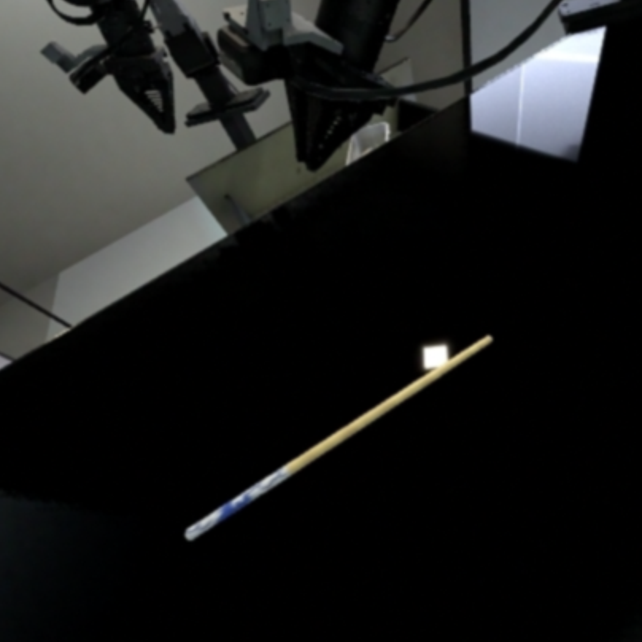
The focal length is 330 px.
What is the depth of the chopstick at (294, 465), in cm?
22.0
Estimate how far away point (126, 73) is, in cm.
43.9
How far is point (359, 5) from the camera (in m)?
0.242
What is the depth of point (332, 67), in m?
0.256
